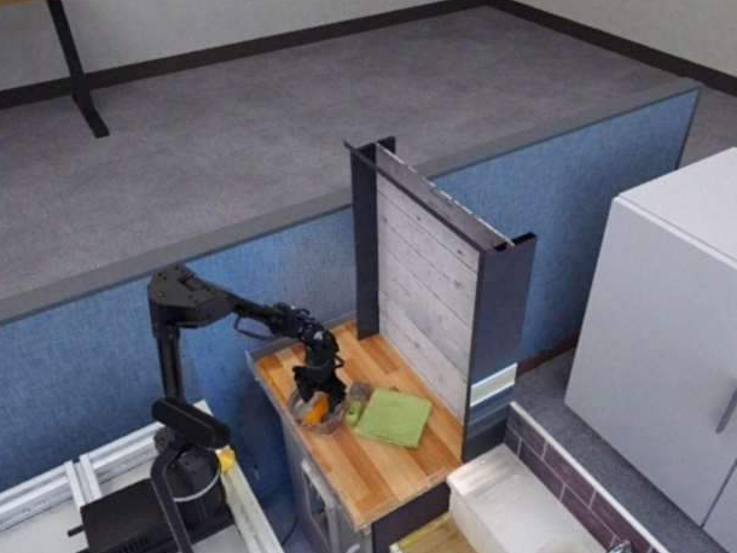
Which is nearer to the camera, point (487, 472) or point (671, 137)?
point (487, 472)

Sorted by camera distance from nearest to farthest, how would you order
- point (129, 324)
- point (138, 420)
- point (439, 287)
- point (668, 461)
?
point (439, 287) → point (129, 324) → point (138, 420) → point (668, 461)

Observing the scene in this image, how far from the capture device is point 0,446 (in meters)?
1.117

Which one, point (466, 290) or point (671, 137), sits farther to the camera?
point (671, 137)

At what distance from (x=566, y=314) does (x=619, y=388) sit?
371 millimetres

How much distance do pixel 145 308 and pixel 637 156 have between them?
4.171 ft

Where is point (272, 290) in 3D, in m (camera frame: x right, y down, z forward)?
(-0.187, 0.027, 1.249)

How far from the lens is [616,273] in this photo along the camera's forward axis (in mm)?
1439

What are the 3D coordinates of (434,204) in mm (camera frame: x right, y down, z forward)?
(96, -105, 930)

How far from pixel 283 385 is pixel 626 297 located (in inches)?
31.51

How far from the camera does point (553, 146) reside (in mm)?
1460

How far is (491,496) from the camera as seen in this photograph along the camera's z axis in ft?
3.250

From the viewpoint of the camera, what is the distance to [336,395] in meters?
1.070

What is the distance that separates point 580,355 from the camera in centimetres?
165.3

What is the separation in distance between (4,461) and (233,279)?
50.9 centimetres

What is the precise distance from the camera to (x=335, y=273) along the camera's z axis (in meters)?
1.313

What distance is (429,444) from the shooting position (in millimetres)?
1071
